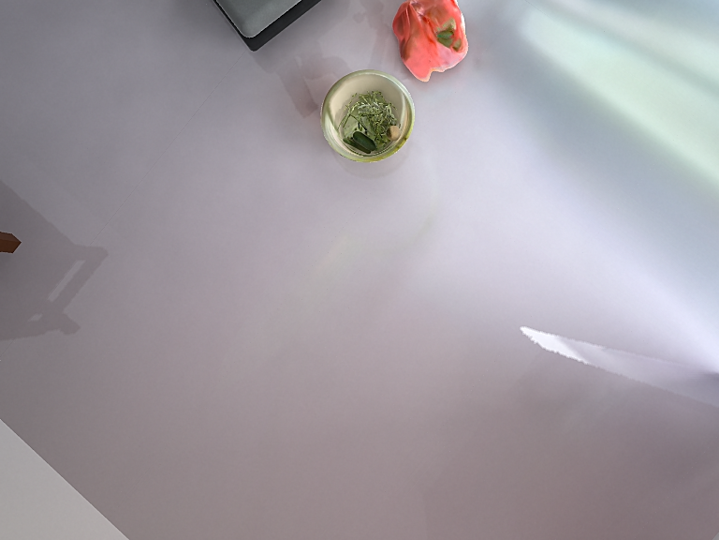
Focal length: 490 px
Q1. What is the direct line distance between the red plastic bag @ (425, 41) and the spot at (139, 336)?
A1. 5.5 feet

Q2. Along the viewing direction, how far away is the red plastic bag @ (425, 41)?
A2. 6.3 feet

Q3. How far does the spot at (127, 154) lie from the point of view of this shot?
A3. 6.8 feet

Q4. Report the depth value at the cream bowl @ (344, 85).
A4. 6.2 feet

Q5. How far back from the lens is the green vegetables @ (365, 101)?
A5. 6.4 feet

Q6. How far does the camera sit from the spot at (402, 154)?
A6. 6.5 feet

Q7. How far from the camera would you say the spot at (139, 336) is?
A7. 6.6 feet

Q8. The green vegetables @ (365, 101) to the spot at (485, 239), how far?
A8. 2.4 feet

